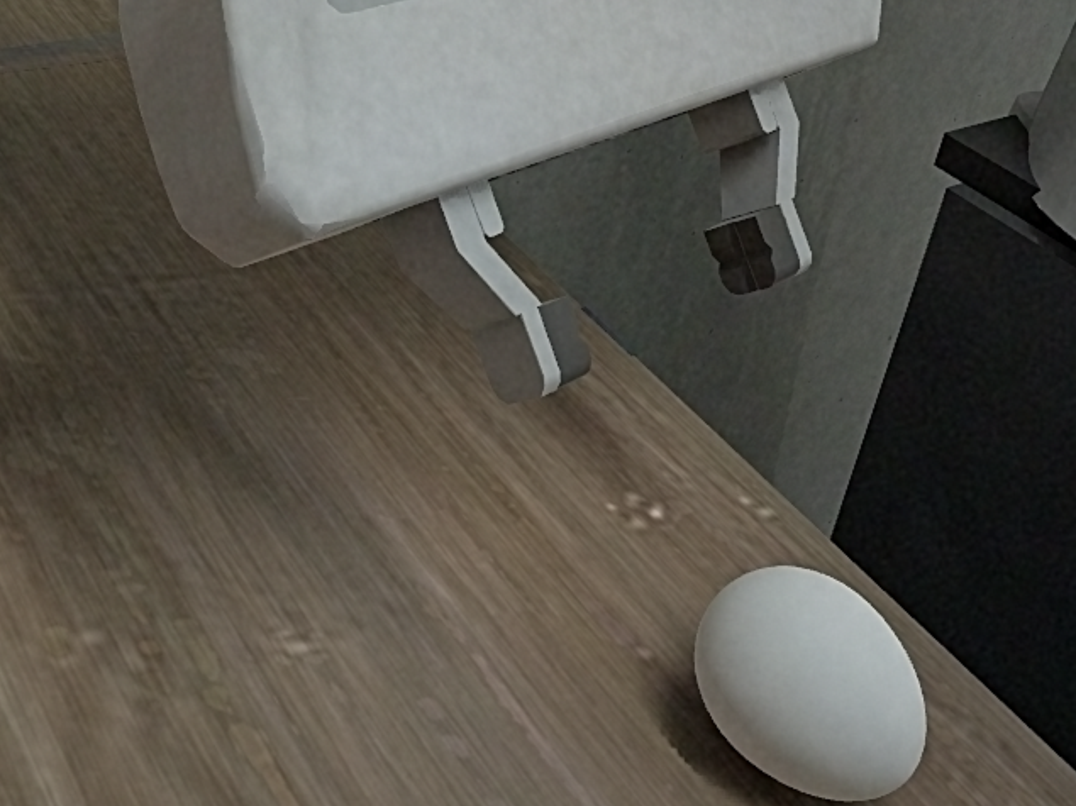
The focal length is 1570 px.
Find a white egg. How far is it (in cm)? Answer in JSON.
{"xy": [817, 722], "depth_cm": 33.2}
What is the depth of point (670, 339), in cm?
132.4
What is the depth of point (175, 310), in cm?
48.4
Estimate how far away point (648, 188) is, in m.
1.212
